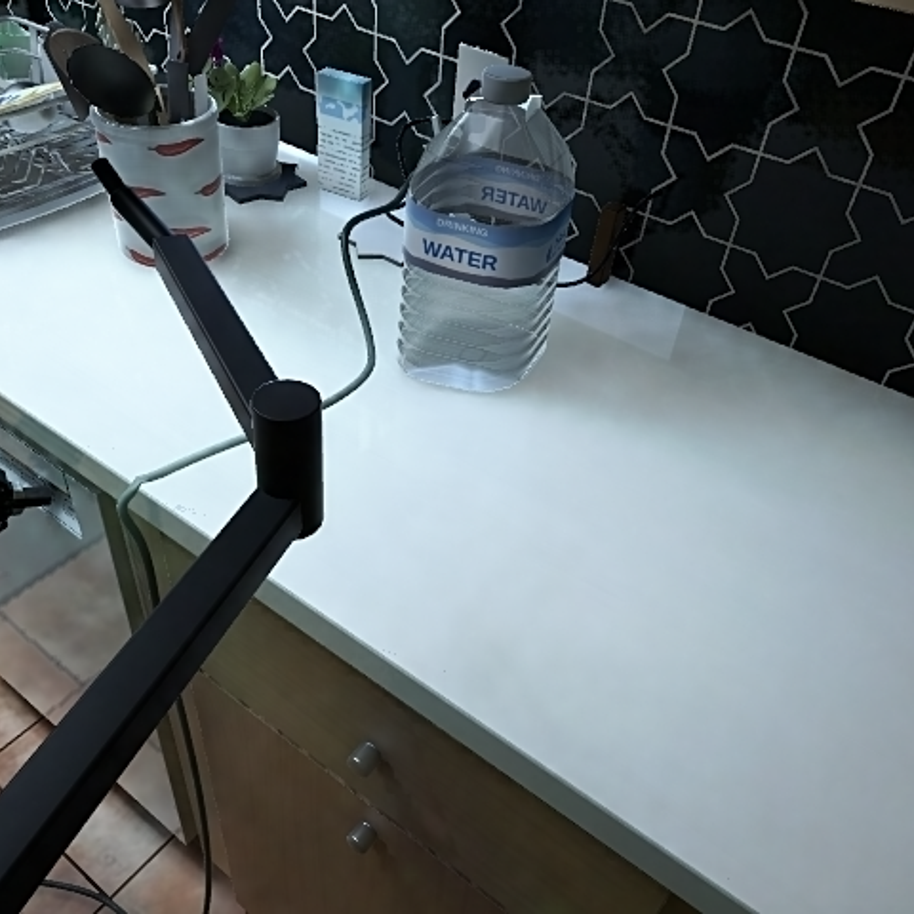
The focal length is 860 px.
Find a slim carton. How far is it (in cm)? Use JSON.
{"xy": [353, 145], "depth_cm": 116.1}
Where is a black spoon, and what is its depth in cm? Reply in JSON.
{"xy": [98, 67], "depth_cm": 82.2}
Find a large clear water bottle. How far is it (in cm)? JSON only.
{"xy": [501, 305], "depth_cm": 83.0}
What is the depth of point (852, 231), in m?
0.908
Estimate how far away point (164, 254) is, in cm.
41.9
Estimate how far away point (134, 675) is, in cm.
26.5
